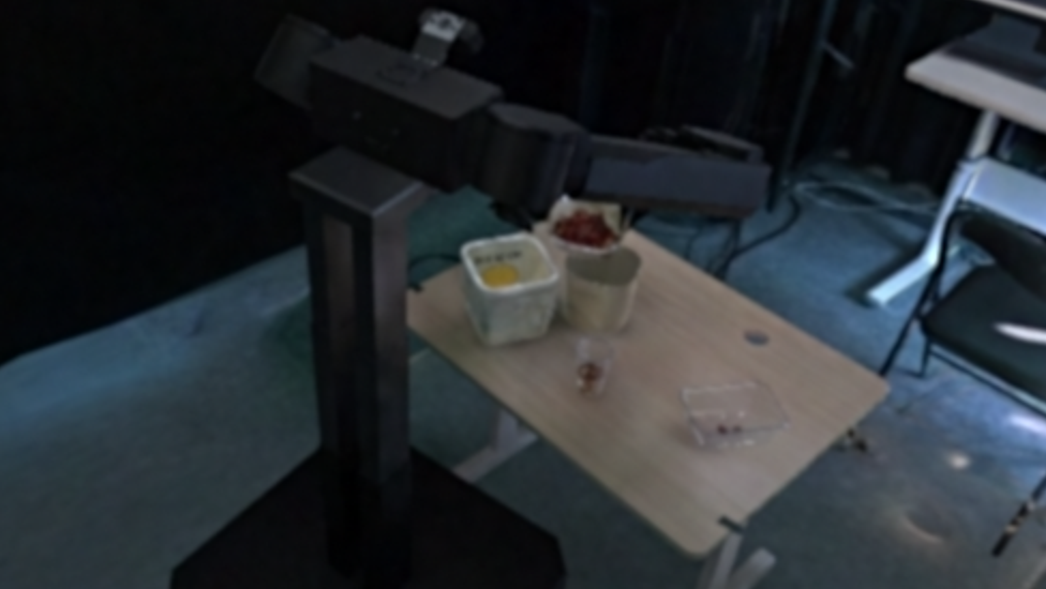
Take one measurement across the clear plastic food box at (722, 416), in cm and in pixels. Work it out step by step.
Actual span: about 17.0 cm
Endpoints: (684, 421), (782, 410)
Apparent span = sqrt((782 - 684)^2 + (421 - 410)^2) = 99 px
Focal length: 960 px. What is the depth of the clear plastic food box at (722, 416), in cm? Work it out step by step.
Depth = focal length * actual span / apparent span = 960 * 17.0 / 99 = 164.8 cm
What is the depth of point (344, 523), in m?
1.754
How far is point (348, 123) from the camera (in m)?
1.344
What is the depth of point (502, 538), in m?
1.941
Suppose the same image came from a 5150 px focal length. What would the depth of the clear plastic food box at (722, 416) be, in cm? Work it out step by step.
Depth = focal length * actual span / apparent span = 5150 * 17.0 / 99 = 884.3 cm
